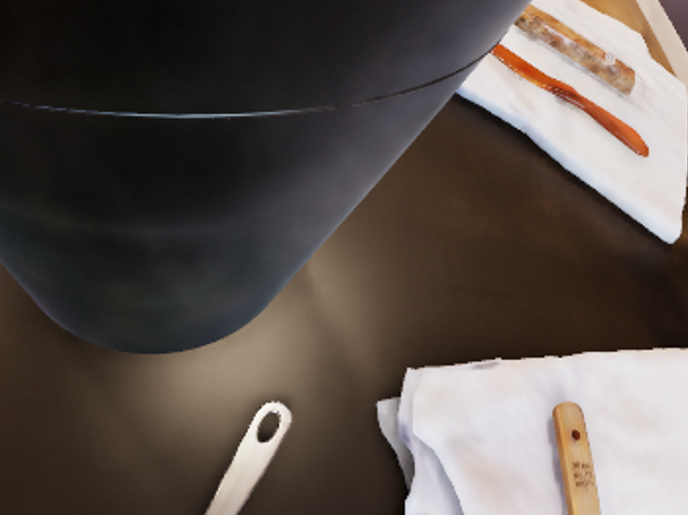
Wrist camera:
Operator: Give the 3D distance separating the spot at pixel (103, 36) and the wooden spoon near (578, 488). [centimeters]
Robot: 31.6
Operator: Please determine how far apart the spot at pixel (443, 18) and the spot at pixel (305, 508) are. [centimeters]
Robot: 24.7
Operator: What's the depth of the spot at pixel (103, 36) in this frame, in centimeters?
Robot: 9.4
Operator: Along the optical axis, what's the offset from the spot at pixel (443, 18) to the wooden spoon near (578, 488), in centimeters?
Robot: 19.2
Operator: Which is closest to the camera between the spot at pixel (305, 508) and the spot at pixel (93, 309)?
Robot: spot at pixel (93, 309)
